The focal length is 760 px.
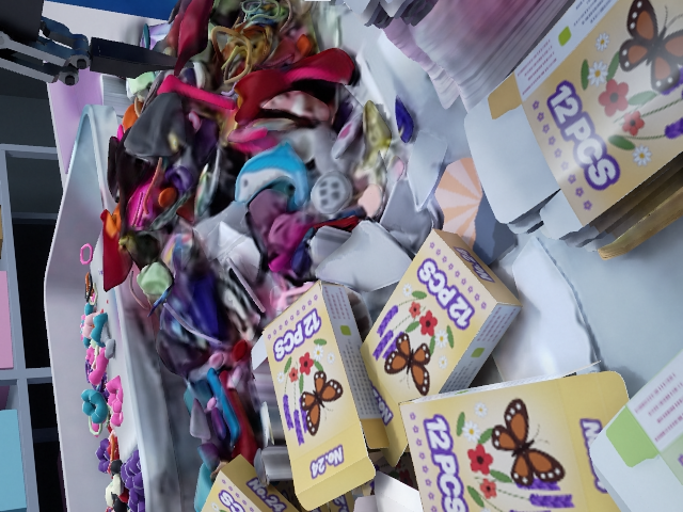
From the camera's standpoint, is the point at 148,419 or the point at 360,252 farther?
the point at 148,419

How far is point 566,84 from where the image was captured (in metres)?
0.313

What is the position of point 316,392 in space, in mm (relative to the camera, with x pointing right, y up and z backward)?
(-15, -81, -449)

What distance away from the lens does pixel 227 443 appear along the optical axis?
55.2 cm

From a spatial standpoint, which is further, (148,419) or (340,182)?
(148,419)

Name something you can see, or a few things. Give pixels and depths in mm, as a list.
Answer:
- yellow box [318,412]: 446 mm
- dark red scrap [196,45]: 435 mm

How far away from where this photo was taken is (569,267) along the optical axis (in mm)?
357

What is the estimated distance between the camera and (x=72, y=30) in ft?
4.885

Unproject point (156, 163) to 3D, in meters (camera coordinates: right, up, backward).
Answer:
(-0.144, 0.072, -0.591)

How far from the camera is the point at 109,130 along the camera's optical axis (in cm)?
83.7

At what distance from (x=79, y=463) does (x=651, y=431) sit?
2.866ft

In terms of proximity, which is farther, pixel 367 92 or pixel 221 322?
pixel 221 322

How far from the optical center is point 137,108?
660 millimetres

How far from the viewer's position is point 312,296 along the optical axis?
463mm

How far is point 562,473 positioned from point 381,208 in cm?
22.5

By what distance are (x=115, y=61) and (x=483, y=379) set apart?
278mm

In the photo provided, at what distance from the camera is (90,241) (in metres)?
1.063

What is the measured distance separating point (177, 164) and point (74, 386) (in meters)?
0.581
